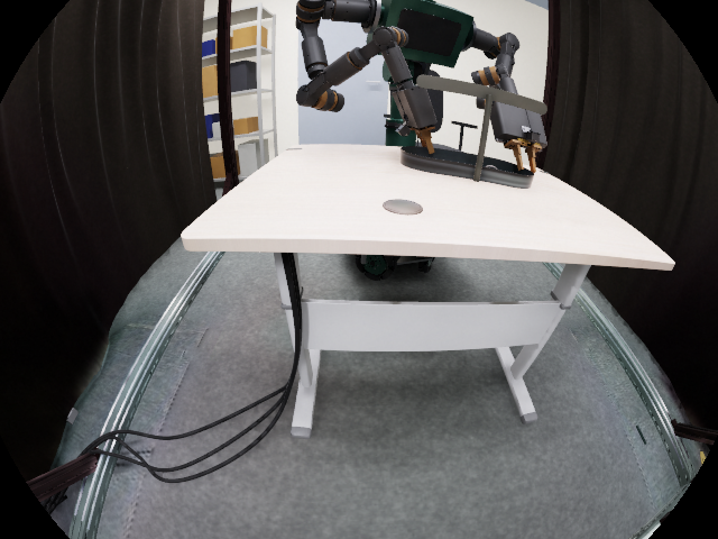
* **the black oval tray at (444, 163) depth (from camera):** 18.2 inches
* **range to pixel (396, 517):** 18.1 inches
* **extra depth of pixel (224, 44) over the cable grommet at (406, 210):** 27.6 inches
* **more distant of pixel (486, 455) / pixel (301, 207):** pixel (486, 455)
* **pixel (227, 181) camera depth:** 57.0 inches
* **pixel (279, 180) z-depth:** 16.3 inches
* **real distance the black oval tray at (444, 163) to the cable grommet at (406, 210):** 8.8 inches
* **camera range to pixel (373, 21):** 24.6 inches
